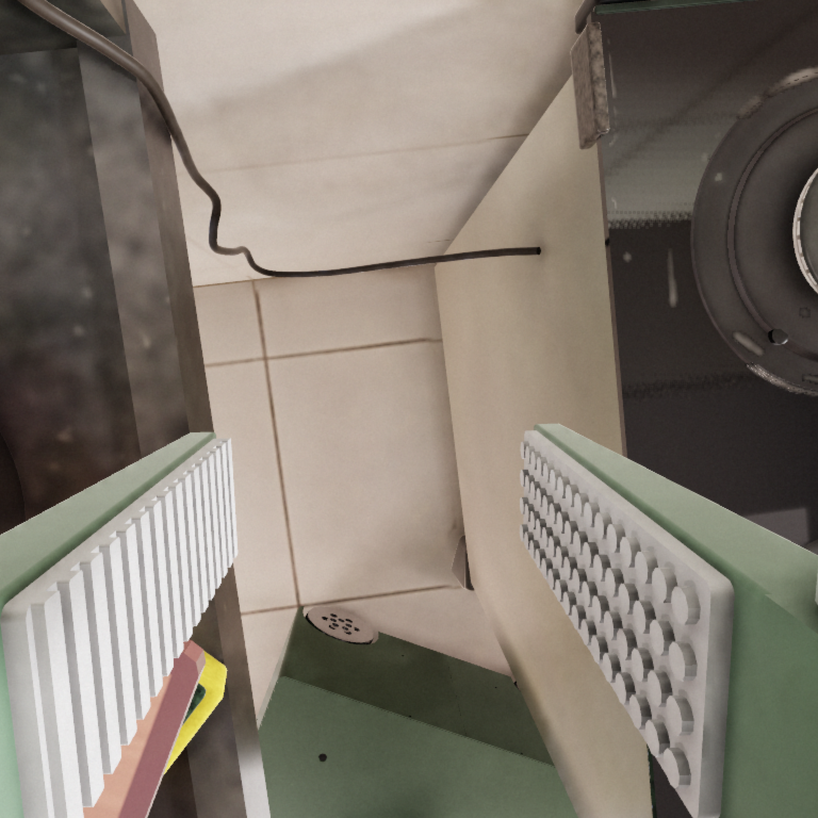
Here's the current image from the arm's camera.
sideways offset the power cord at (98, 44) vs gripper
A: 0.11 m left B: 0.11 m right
A
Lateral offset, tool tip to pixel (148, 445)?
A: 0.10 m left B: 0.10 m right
A
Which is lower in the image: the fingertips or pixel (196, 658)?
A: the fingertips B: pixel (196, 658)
B
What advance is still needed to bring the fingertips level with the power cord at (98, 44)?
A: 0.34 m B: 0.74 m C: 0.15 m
C
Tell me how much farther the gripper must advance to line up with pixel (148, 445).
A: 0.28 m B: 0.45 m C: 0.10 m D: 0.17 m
D
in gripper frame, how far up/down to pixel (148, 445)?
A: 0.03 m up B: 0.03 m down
B
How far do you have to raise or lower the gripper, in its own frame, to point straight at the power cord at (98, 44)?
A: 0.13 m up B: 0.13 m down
A
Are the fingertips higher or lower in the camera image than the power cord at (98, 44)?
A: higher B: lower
B
